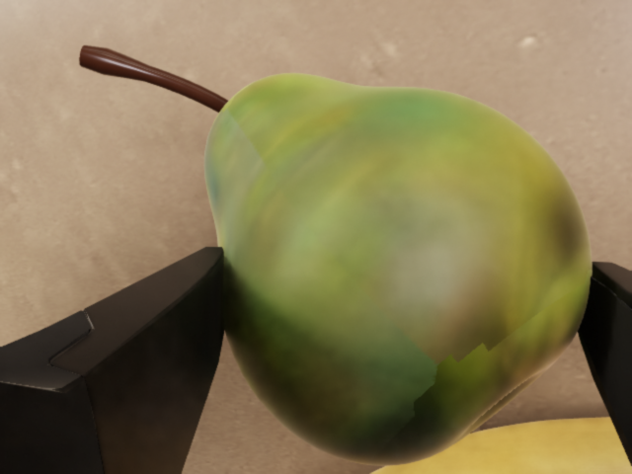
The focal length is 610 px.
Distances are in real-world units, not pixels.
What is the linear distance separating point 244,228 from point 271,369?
0.023m

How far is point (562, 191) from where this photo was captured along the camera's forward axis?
9.5 cm

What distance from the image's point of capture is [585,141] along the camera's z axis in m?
0.168

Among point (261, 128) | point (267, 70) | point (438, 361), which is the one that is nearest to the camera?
point (438, 361)

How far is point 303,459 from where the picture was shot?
0.229 metres

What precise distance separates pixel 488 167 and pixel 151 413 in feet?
0.189

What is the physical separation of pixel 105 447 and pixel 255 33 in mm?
154

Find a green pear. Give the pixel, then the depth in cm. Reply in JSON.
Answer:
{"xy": [351, 259], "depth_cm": 8.5}

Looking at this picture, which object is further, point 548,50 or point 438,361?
point 548,50

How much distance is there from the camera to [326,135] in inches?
3.78

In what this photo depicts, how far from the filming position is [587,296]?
0.325 feet

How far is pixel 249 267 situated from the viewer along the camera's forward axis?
0.313 feet

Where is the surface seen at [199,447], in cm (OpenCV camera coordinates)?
(-4.7, 8.5, 24.5)

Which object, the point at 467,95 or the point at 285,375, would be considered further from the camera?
the point at 467,95

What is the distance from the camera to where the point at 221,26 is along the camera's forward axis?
0.196 metres

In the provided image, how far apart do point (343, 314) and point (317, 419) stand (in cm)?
2.0

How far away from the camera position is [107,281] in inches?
9.43

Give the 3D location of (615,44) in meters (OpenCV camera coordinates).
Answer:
(0.079, -0.051, 0.159)
